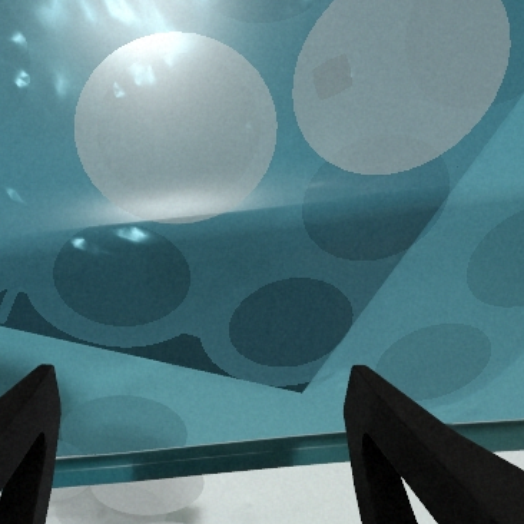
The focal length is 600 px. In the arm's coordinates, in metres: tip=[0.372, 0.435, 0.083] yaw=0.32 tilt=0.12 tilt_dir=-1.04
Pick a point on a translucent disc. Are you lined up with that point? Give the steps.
Translucent disc: pixel (388, 86)
Where the gripper would land: (192, 185)
Error right in the picture ≈ 0.058 m
Error up in the picture ≈ 0.031 m
Picture right, in the arm's axes = (cos(yaw), sin(yaw)) = (cos(0.32), sin(0.32)) = (0.949, 0.315)
Picture up, in the arm's axes = (-sin(yaw), cos(yaw)) = (-0.315, 0.949)
Move = error right · picture right + error up · picture up = 0.058 · (0.949, 0.315) + 0.031 · (-0.315, 0.949) = (0.045, 0.048) m
Target = tip + move = (0.372, 0.435) + (0.045, 0.048) = (0.417, 0.483) m
Distance to move = √(0.045² + 0.048²) = 0.066 m
Lined up (within 0.02 m)? 0.066 ≥ 0.02, so no
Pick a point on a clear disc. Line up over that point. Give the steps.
Clear disc: pixel (122, 506)
Where the gripper would land: (192, 185)
Error right in the picture ≈ -0.038 m
Error up in the picture ≈ -0.200 m
Picture right, in the arm's axes = (cos(yaw), sin(yaw)) = (cos(0.32), sin(0.32)) = (0.949, 0.315)
Picture up, in the arm's axes = (-sin(yaw), cos(yaw)) = (-0.315, 0.949)
Move = error right · picture right + error up · picture up = -0.038 · (0.949, 0.315) + (-0.200) · (-0.315, 0.949) = (0.027, -0.202) m
Target = tip + move = (0.372, 0.435) + (0.027, -0.202) = (0.399, 0.233) m
Distance to move = √(0.027² + (-0.202)²) = 0.204 m
Lined up to begin with (within 0.02 m)? 0.204 ≥ 0.02, so no
